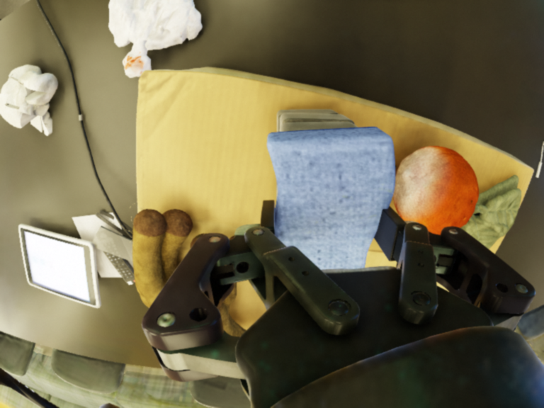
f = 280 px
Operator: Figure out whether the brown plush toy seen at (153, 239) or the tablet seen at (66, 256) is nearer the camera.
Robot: The brown plush toy
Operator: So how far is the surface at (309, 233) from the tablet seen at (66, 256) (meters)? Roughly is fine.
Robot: 0.69 m
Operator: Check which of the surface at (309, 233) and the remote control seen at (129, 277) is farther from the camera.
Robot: The remote control seen at (129, 277)
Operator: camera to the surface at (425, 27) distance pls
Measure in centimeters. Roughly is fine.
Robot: 39 cm
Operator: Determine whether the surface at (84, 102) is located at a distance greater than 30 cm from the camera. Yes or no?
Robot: Yes
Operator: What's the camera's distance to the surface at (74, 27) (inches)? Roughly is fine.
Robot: 15 in
